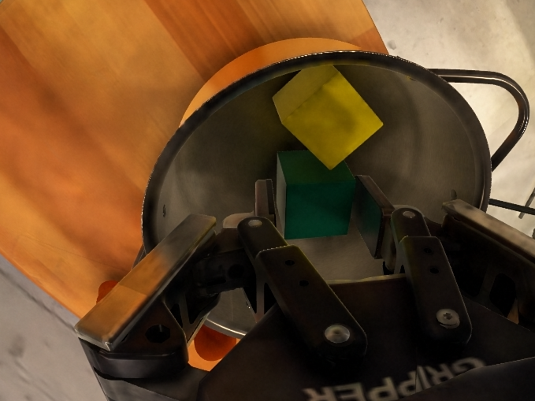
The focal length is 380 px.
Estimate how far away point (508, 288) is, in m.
0.098
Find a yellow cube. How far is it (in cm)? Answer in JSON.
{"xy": [338, 119], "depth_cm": 13.6}
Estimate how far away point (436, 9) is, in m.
0.683
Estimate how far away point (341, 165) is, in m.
0.161
